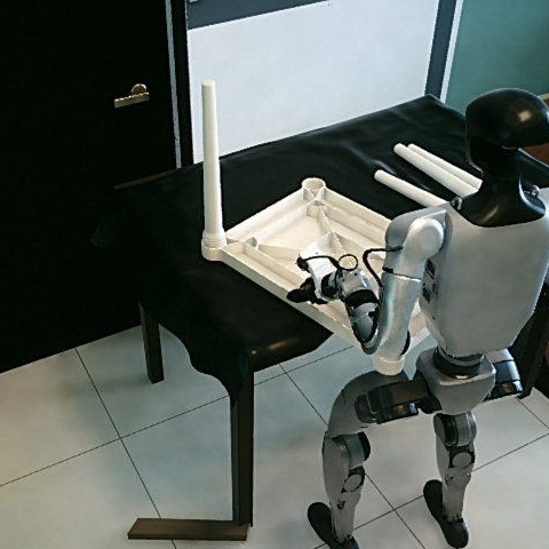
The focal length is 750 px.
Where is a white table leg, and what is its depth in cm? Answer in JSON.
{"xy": [211, 190], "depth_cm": 166.9}
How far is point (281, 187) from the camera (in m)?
2.03
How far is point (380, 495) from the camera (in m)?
2.13
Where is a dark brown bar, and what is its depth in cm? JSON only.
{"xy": [188, 527], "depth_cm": 203.8}
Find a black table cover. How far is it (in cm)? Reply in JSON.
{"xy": [190, 288], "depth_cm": 170.8}
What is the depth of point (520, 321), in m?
1.37
